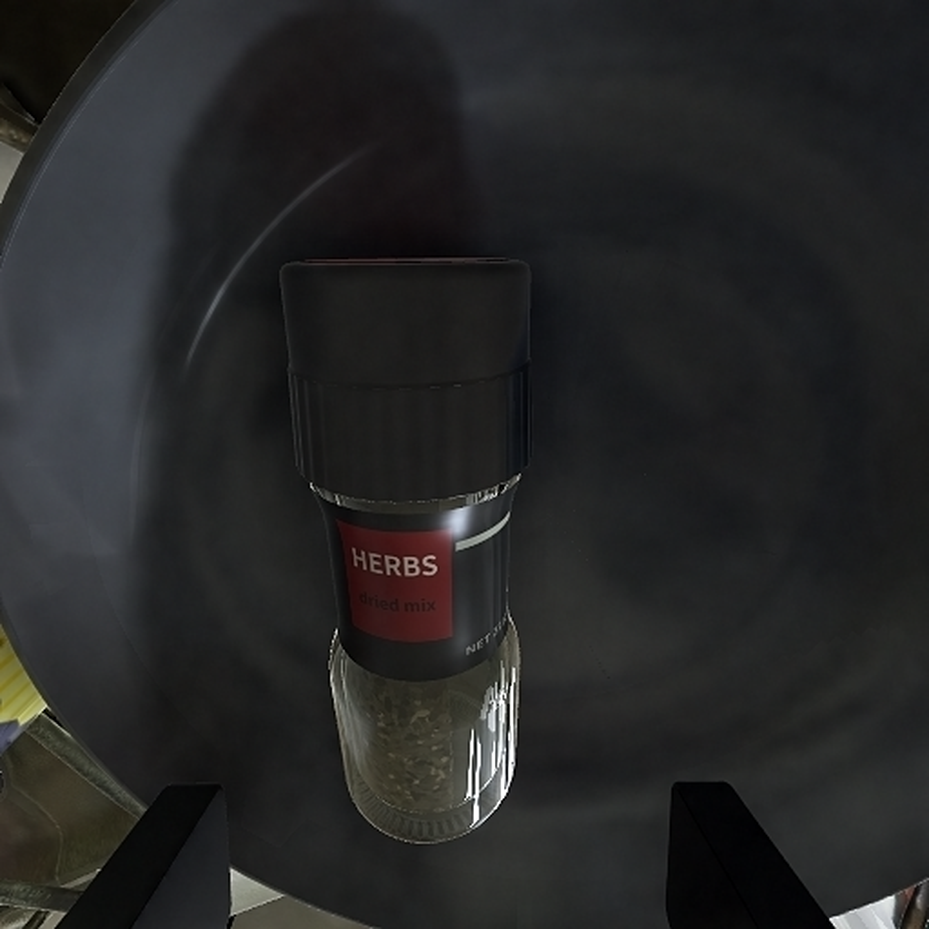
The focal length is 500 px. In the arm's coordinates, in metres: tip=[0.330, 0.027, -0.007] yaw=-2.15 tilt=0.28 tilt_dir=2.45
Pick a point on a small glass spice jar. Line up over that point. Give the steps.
Small glass spice jar: pixel (418, 601)
Where the gripper would land: (457, 674)
Gap right in the picture ≈ -0.006 m
Gap up in the picture ≈ 0.019 m
Picture right, in the arm's axes = (cos(yaw), sin(yaw)) = (cos(-2.15), sin(-2.15)) = (-0.547, -0.837)
Picture up, in the arm's axes = (-sin(yaw), cos(yaw)) = (0.837, -0.547)
Move = gap right × picture right + gap up × picture up = -0.006 × (-0.547, -0.837) + 0.019 × (0.837, -0.547) = (0.019, -0.005) m
Goal = tip + move = (0.330, 0.027) + (0.019, -0.005) = (0.349, 0.022) m
Length of the move = √(0.019² + (-0.005)²) = 0.01965 m
Lined up before moving (within 0.02 m)? 0.01965 < 0.02, so yes
